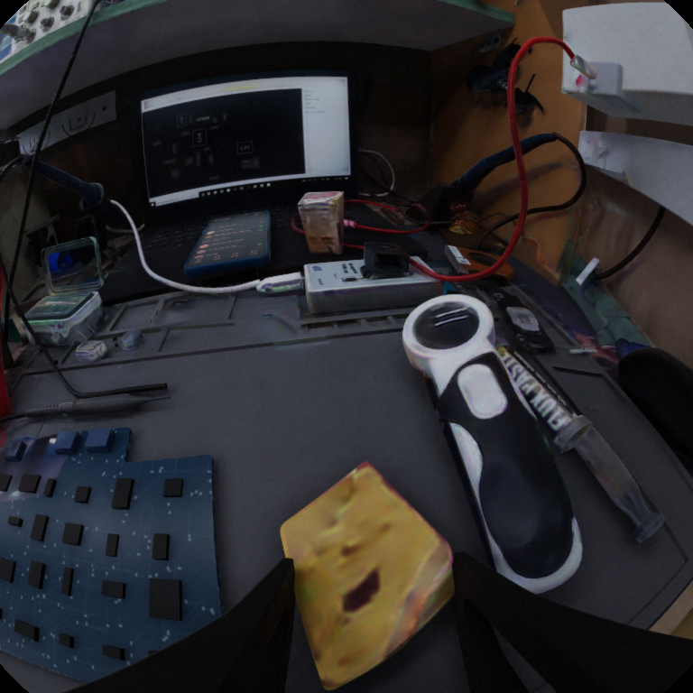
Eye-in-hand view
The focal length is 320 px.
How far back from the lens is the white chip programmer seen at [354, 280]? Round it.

22 centimetres

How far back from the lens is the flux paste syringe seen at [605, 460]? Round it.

10 centimetres

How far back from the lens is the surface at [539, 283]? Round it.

28 centimetres

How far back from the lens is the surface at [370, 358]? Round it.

19 centimetres

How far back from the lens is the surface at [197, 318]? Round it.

22 centimetres

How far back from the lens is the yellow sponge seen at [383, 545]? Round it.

9 centimetres

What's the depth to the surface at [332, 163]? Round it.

43 centimetres

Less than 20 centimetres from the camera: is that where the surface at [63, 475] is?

yes

